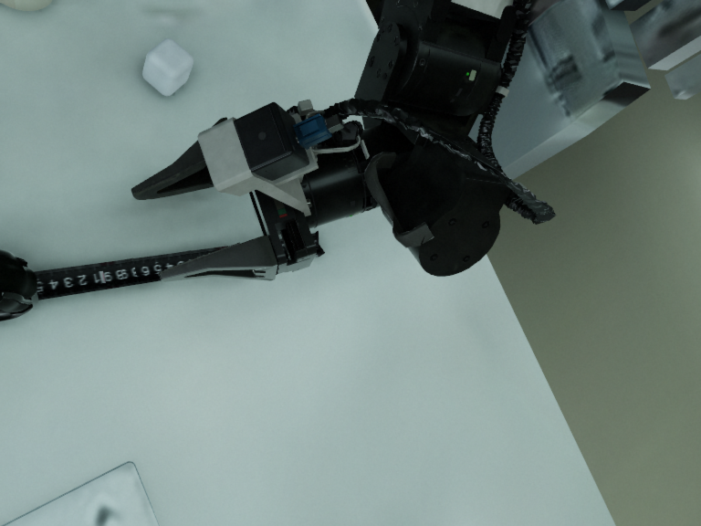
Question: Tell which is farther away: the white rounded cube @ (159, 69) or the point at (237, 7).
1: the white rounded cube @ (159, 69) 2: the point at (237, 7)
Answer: 2

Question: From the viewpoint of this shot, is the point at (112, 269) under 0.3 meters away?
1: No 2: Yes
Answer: 1

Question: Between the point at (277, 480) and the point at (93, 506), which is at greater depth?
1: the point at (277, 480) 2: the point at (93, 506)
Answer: 1

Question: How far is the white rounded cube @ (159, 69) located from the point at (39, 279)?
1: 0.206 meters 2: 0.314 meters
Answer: 1

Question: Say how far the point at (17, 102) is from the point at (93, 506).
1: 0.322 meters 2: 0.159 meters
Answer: 1

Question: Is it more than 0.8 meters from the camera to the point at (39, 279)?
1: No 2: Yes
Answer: 1

